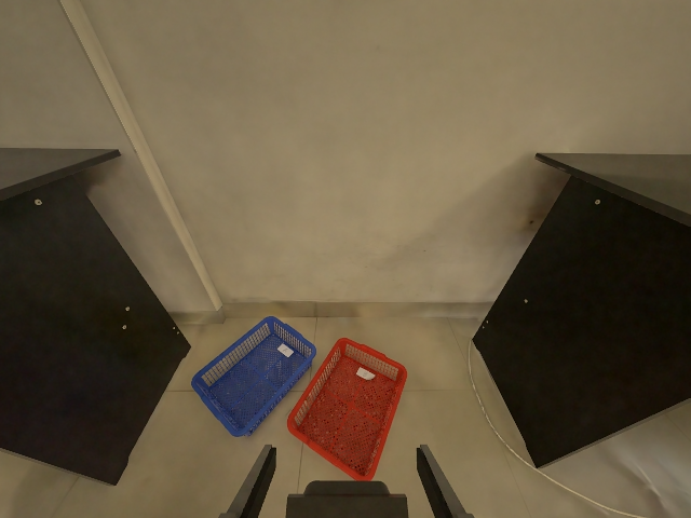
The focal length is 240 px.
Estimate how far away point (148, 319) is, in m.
0.740
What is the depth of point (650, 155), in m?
0.631
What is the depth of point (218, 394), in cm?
81.3
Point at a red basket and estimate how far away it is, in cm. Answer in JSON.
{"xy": [339, 344], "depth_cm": 88.4}
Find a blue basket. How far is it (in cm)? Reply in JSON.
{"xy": [197, 383], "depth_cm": 76.3}
